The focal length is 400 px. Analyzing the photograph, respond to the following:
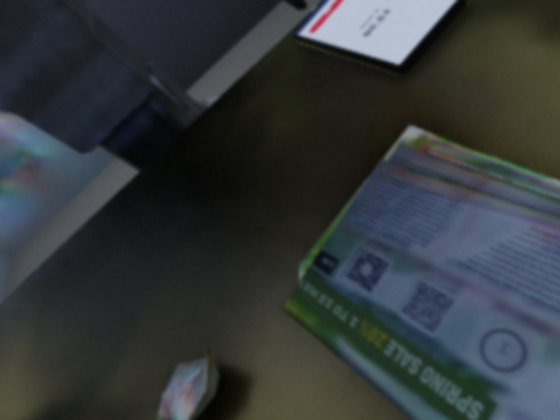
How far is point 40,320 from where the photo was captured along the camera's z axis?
1.396 ft

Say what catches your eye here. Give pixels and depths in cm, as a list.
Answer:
- crumpled paper [174, 401]: 25.0 cm
- phone [383, 36]: 30.2 cm

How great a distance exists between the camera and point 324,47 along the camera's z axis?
0.345 metres

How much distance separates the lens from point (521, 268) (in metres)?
0.157

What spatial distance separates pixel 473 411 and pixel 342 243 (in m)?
0.096

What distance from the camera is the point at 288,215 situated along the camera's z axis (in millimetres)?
284

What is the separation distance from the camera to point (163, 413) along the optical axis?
25.2cm

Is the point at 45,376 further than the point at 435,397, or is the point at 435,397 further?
the point at 45,376

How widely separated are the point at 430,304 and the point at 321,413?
0.267 ft

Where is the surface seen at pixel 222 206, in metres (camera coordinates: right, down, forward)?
(-0.046, -0.004, 0.336)

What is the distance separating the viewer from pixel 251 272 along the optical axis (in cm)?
28.0

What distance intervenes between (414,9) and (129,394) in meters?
0.351

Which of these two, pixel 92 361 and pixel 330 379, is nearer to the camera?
pixel 330 379

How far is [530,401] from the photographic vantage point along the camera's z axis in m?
0.137

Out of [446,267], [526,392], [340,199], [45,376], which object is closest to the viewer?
[526,392]

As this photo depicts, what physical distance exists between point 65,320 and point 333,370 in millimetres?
295

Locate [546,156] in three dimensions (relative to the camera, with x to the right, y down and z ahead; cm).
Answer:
(13.5, -2.7, 19.4)

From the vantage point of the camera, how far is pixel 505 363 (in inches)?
5.77
